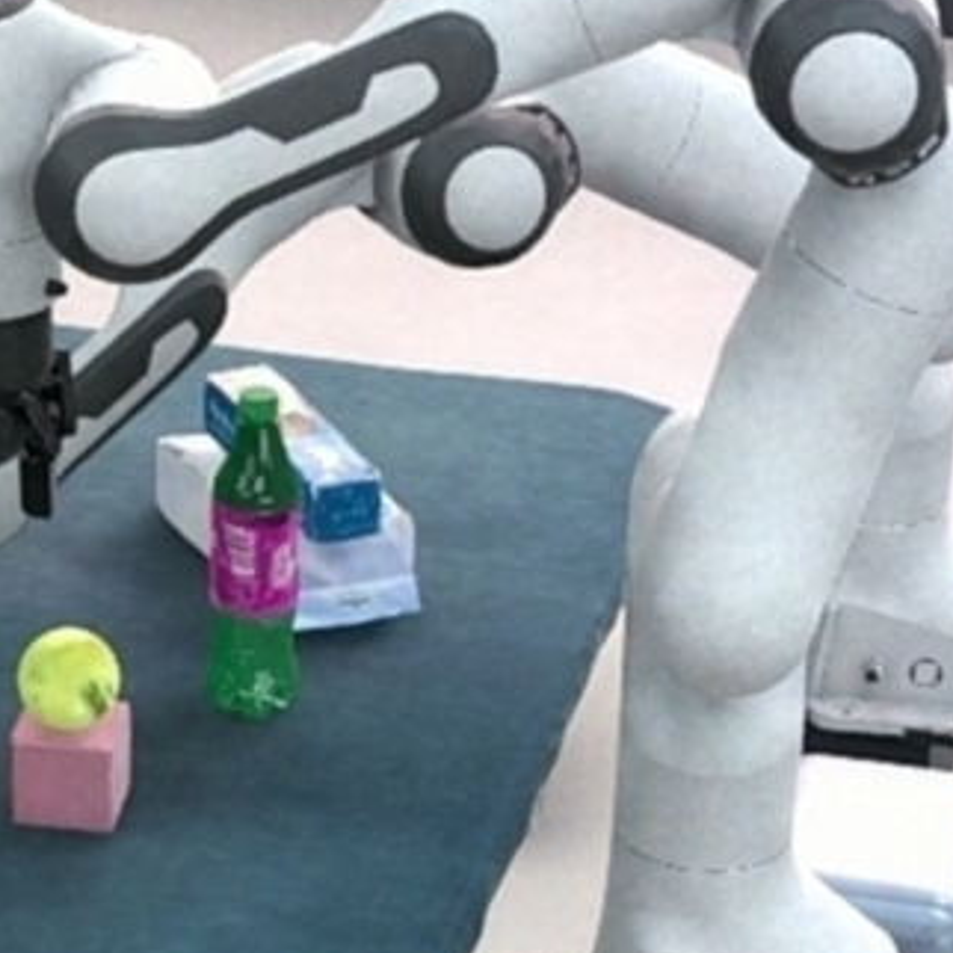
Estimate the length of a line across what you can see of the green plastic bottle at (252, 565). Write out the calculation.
True span ≈ 6.1 cm
Endpoints: (210, 565), (298, 567)
Apparent span = √((298 - 210)² + (567 - 565)²) = 88 px
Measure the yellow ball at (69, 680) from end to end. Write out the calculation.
True span ≈ 6.6 cm
Endpoints: (17, 680), (117, 680)
Apparent span = 117 - 17 = 100 px
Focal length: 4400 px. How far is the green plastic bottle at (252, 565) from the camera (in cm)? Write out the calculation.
Distance from the camera = focal length × true span / apparent span = 4400 × 6.1 / 88 = 305.0 cm
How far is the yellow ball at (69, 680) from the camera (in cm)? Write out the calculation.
Distance from the camera = focal length × true span / apparent span = 4400 × 6.6 / 100 = 290.4 cm
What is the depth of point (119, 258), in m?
2.389
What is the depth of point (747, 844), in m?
2.643
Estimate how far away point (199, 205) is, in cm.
237.9
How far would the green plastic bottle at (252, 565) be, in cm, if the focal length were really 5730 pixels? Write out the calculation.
Distance from the camera = focal length × true span / apparent span = 5730 × 6.1 / 88 = 397.2 cm
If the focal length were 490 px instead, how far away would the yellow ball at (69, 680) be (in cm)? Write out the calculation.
Distance from the camera = focal length × true span / apparent span = 490 × 6.6 / 100 = 32.3 cm
